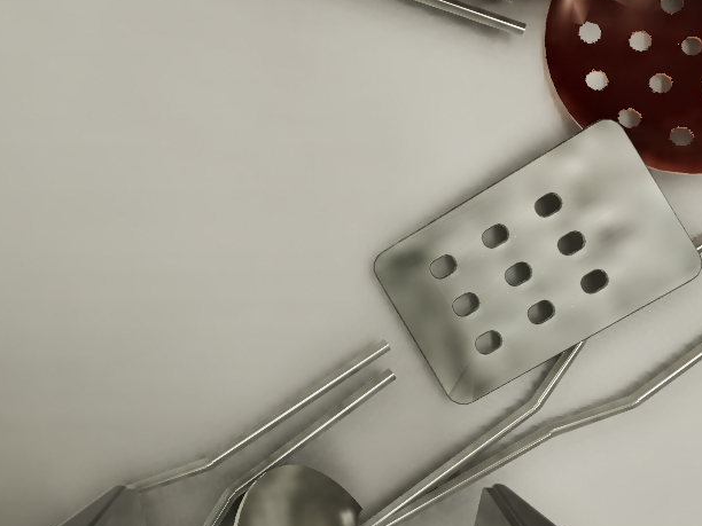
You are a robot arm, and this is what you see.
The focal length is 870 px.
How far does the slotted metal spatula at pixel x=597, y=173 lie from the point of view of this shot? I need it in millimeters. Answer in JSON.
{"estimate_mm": 137}

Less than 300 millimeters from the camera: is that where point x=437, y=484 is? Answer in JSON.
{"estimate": true}

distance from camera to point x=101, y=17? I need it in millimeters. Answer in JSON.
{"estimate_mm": 140}

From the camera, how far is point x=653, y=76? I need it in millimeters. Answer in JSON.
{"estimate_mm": 148}

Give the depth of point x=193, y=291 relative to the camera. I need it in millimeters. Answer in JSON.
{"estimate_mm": 137}

